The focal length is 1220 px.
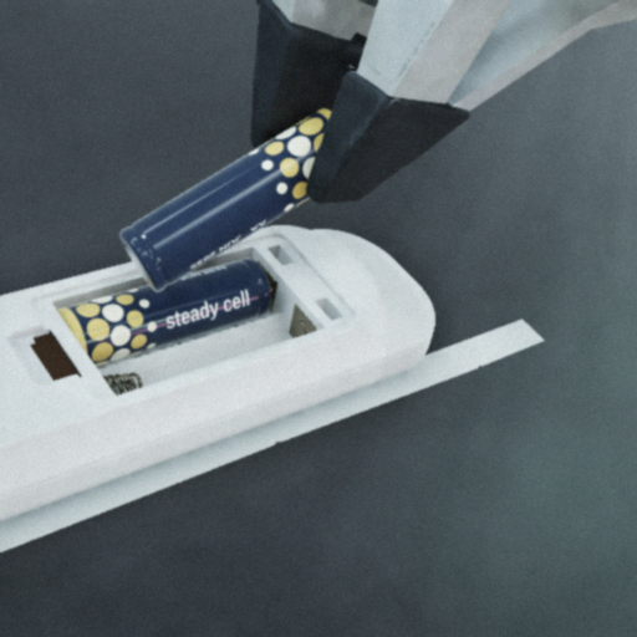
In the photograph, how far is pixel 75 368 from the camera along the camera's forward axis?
0.825 feet

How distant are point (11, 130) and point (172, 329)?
103 mm

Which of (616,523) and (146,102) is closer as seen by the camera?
(616,523)

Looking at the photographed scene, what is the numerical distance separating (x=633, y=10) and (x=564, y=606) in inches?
4.66

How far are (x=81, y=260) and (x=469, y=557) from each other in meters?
0.121

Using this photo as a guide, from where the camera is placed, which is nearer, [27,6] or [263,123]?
[263,123]

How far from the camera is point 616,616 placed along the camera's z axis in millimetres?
250

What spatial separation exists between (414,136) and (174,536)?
93 millimetres

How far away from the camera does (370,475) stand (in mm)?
267

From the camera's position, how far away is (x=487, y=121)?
1.274 feet

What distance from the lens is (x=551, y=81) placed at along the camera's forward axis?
0.416 metres

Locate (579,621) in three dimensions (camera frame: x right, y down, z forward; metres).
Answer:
(0.053, 0.061, 0.247)

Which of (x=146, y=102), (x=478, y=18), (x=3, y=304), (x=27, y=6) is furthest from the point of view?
(x=27, y=6)

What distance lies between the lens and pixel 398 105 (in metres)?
0.220

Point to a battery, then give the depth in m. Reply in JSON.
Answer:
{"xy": [265, 198], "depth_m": 0.240}

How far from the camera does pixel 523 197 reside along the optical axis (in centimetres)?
35.9

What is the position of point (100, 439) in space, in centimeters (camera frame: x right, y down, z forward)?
(-4.3, 2.4, 24.2)

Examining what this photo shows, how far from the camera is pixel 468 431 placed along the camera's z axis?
28.2 cm
